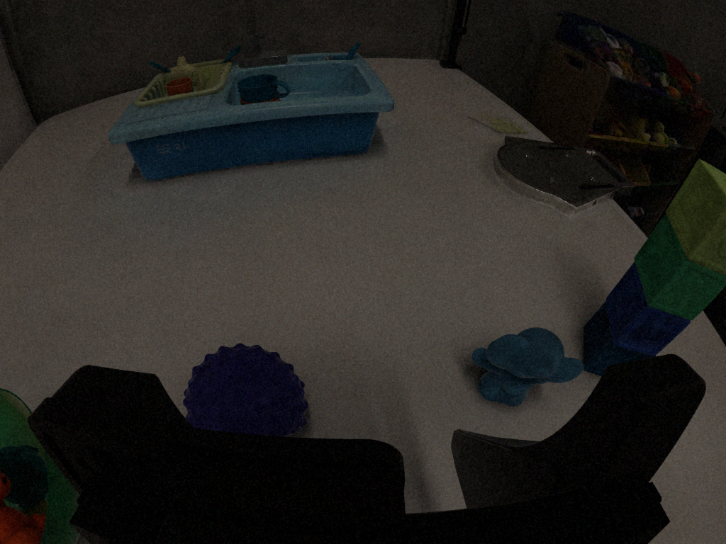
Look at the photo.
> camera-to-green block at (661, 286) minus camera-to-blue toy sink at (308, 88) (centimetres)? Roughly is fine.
-37
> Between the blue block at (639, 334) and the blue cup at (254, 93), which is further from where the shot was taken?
blue cup
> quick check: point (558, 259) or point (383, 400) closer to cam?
point (383, 400)
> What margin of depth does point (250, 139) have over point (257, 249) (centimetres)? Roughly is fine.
7
